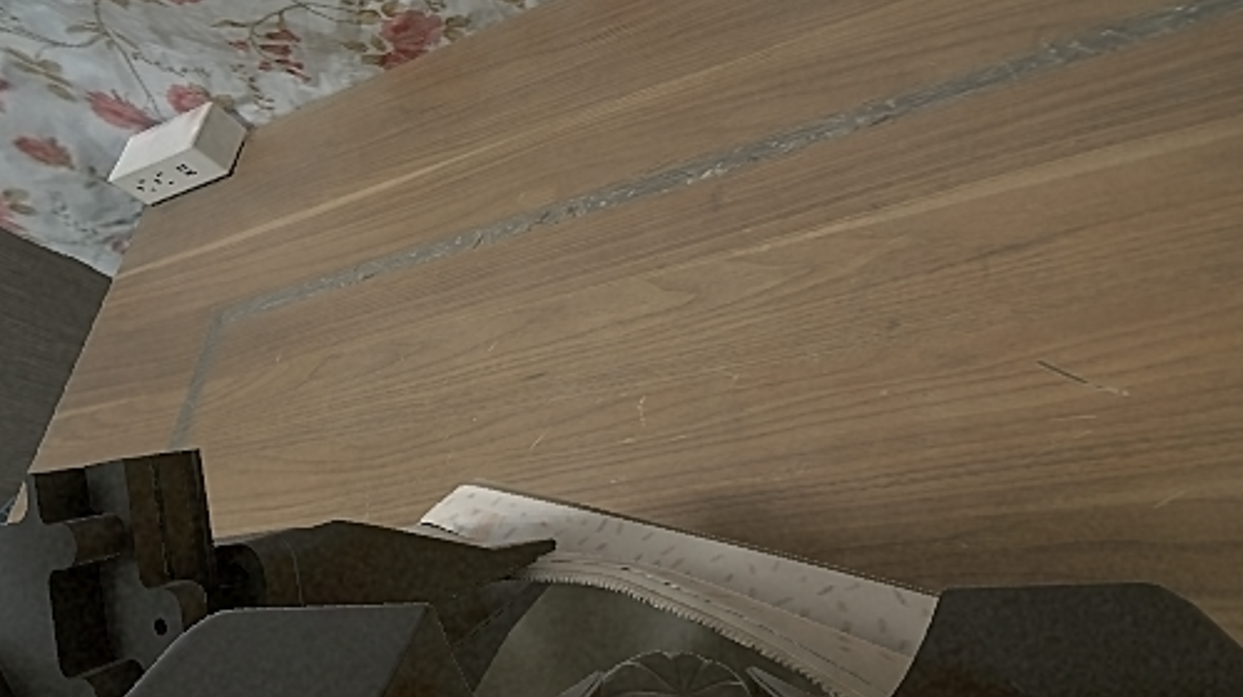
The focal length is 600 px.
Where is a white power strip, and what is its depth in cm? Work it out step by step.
Position in the image: (215, 148)
Opposite edges: (115, 184), (243, 128)
Size in pixels = sqrt((243 - 115)^2 + (184 - 128)^2) = 140 px
True size ≈ 15.5 cm
Depth = focal length * true size / size in pixels = 600 * 15.5 / 140 = 66.4 cm
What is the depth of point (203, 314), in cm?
58.6
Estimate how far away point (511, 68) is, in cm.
55.7
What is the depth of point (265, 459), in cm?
47.0
